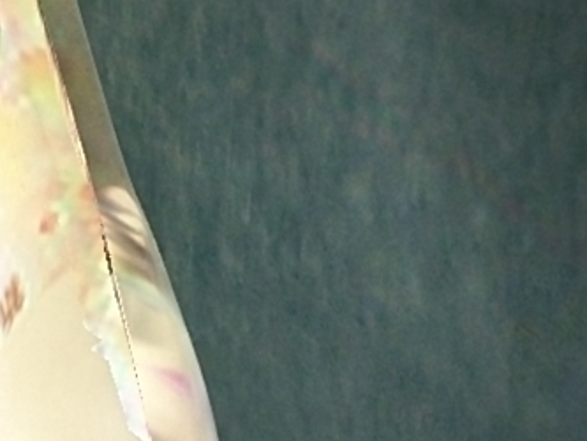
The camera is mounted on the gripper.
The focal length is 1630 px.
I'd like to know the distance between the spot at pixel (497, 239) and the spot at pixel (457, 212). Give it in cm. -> 2.0 centimetres
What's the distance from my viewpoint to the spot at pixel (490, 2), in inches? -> 17.5 inches
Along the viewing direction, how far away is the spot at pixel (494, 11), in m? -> 0.443 metres
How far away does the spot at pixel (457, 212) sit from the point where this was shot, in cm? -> 47.7 centimetres
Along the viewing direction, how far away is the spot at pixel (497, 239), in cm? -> 46.2 centimetres
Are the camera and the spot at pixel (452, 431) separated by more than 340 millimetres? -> yes
